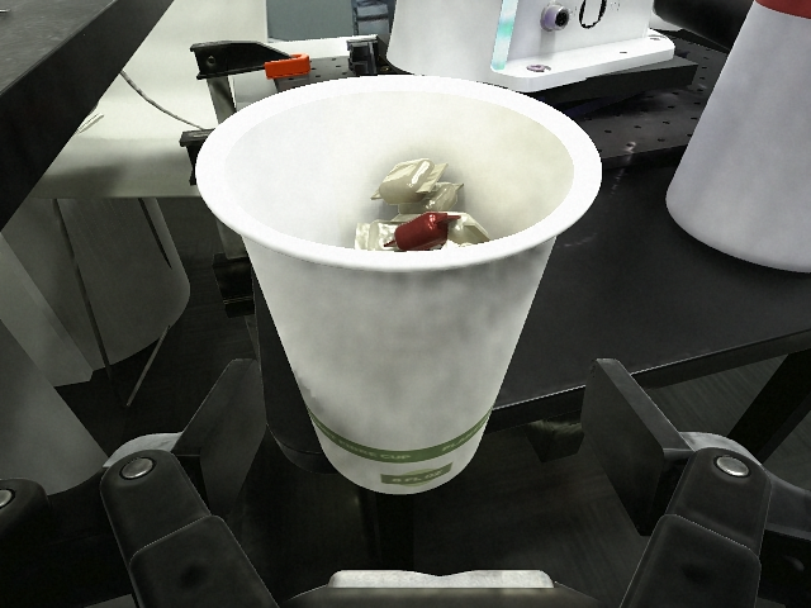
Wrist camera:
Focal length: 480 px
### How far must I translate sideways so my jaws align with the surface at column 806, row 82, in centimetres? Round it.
Estimate: 16 cm right.

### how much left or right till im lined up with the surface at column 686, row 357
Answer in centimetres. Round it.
About 11 cm right, I think.

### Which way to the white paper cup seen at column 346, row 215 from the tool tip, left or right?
Left, no doubt.

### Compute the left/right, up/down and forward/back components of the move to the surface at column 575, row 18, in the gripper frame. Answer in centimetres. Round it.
It's 11 cm right, 12 cm up and 26 cm forward.

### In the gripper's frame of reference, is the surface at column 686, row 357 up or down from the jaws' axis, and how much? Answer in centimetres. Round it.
Shift 3 cm down.

